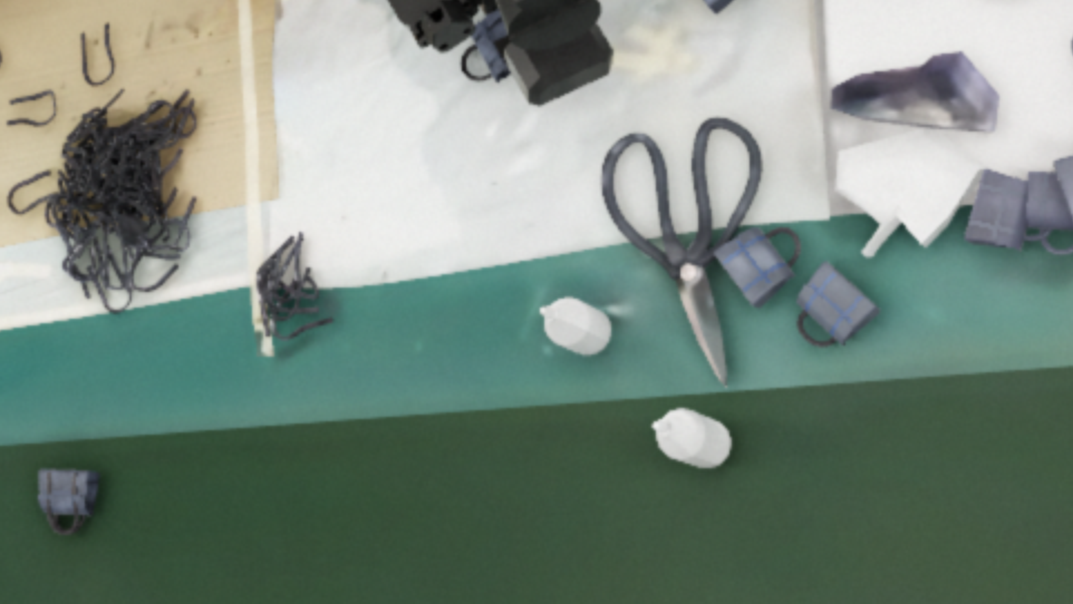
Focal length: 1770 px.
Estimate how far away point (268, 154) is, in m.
1.315
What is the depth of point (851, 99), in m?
1.139
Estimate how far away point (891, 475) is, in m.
1.095
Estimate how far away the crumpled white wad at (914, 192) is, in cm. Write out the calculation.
Actual span ~ 7.6 cm
Edges: (899, 134), (929, 245)
Apparent span = sqrt((929 - 899)**2 + (245 - 134)**2) = 115 px
Depth = focal length * actual span / apparent span = 1770 * 7.6 / 115 = 117.0 cm
